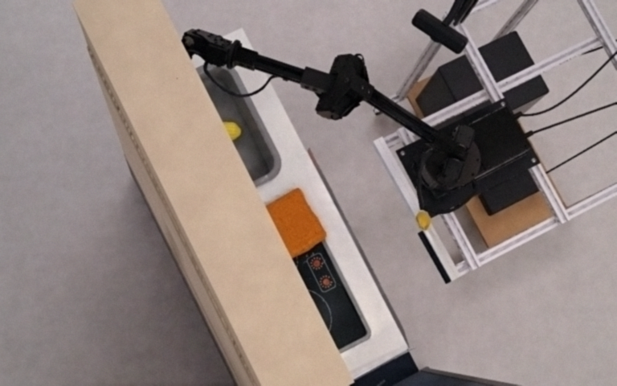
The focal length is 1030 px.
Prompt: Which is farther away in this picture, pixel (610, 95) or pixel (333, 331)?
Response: Pixel (610, 95)

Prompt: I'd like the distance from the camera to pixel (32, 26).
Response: 2.5 metres

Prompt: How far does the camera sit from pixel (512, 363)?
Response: 2.5 metres

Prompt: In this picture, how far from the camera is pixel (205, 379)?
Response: 2.4 metres

